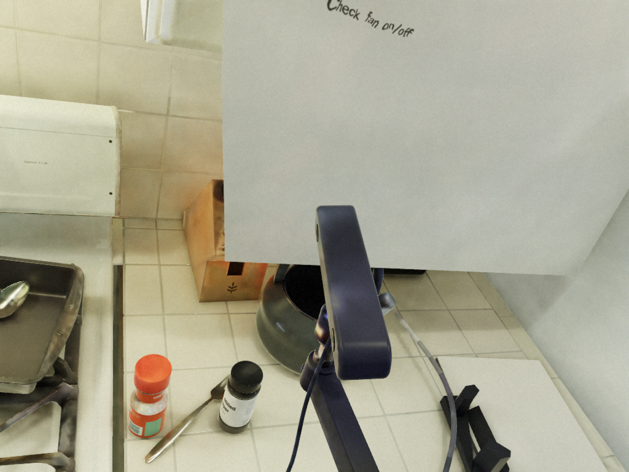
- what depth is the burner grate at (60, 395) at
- 707 mm.
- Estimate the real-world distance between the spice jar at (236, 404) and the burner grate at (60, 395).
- 231 mm.
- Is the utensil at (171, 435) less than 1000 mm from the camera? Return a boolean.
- True
